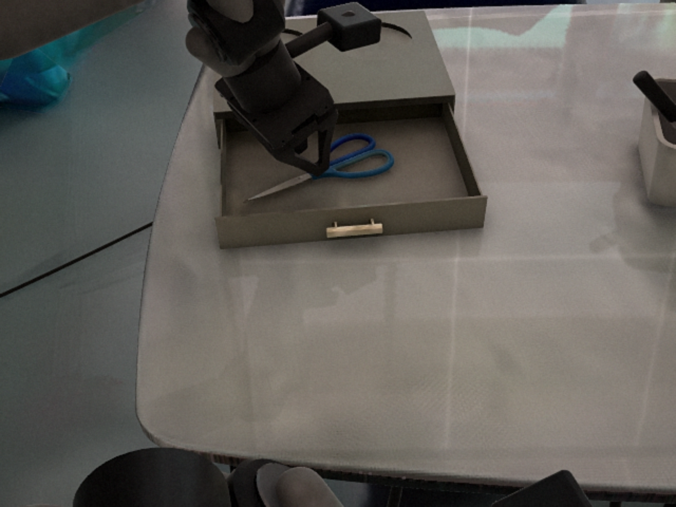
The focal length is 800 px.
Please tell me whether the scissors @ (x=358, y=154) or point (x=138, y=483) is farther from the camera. the scissors @ (x=358, y=154)
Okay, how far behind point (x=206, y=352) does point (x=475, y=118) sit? about 0.222 metres
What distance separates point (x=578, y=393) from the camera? about 0.584 metres
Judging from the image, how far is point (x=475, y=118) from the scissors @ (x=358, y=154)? about 0.143 metres
